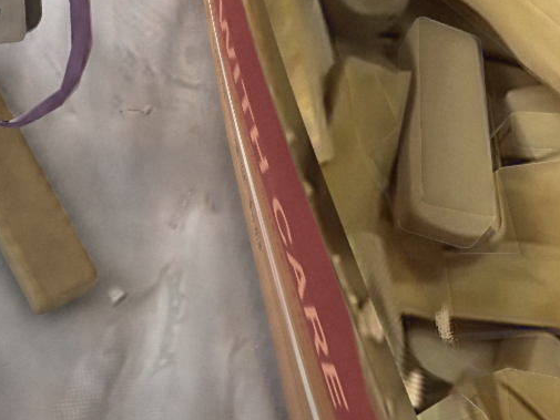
The distance from the camera to the grayish-beige wooden block at column 452, row 136 comes out to thirty-six centimetres.
Looking through the camera, pixel column 61, row 213 is about thirty-eight centimetres away.
Pixel column 37, row 4 sits thirty-four centimetres from the camera.
The z-distance from the camera to pixel column 47, row 53 is forty-three centimetres.
A straight line from the grayish-beige wooden block at column 452, row 136 to pixel column 72, row 257 would be sixteen centimetres long.
As far as I can tell, pixel column 72, row 257 is thirty-eight centimetres from the camera.
